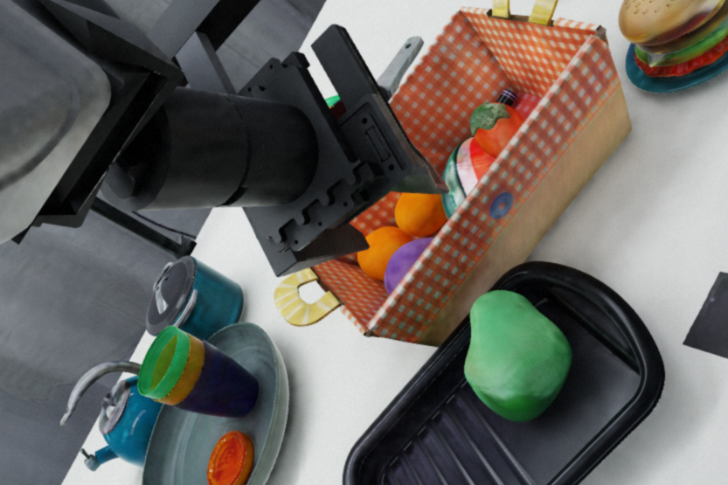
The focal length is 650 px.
<question>How broad is the green pear plush toy at (536, 371), in meters? Round it. Leave out the unit.</question>
<answer>0.07</answer>
<question>Okay, the teal kettle at (127, 433) versus the dark navy cup at (224, 378): which one's closer to the camera?</question>
<answer>dark navy cup</answer>
<question>Q: distance between the green pear plush toy at (536, 371) and the dark navy cup at (224, 378), in meters? Round it. Leave out the unit.</question>
<answer>0.36</answer>
